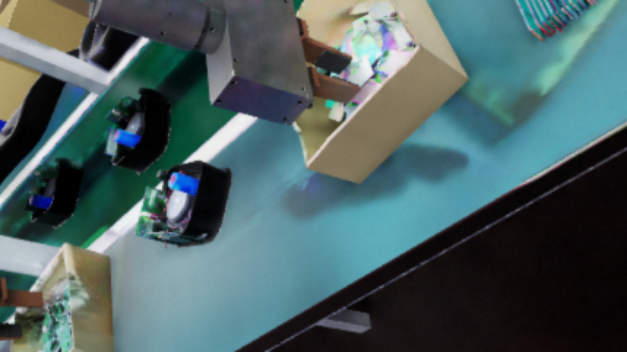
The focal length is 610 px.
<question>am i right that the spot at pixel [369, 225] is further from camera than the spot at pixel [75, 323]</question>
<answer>No.</answer>
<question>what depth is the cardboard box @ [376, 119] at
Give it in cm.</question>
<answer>Close to 59.5 centimeters.</answer>
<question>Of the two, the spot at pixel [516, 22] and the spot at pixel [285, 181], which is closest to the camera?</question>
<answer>The spot at pixel [516, 22] is closest.</answer>
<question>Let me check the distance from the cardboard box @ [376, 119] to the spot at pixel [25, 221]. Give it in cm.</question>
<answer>I'd say 125.1 centimeters.</answer>
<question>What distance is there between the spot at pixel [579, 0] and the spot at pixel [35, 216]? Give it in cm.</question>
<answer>Roughly 124.0 centimeters in a straight line.</answer>
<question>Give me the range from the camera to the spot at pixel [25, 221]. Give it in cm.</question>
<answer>The depth is 159.2 centimeters.</answer>
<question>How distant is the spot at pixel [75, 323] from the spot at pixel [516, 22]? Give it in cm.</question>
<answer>I'd say 74.8 centimeters.</answer>
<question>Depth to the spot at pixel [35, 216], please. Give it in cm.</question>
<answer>The camera is 140.4 centimeters from the spot at pixel [35, 216].</answer>
